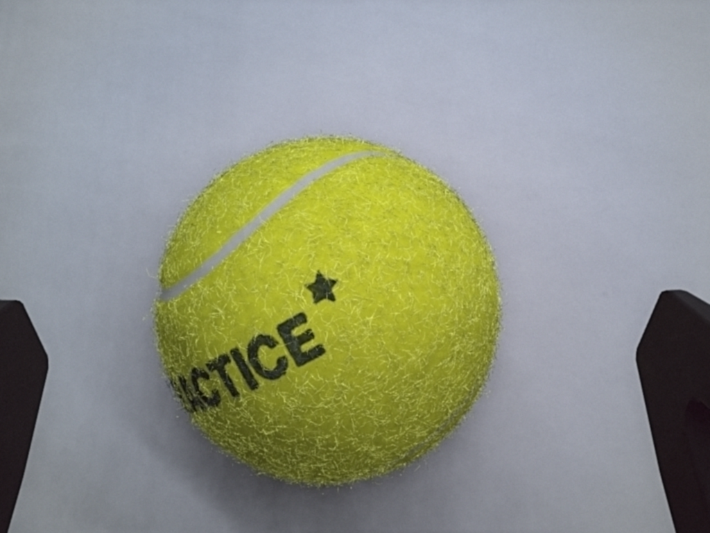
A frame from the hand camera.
### Is the yellow tennis ball more than 4 inches in width?
No

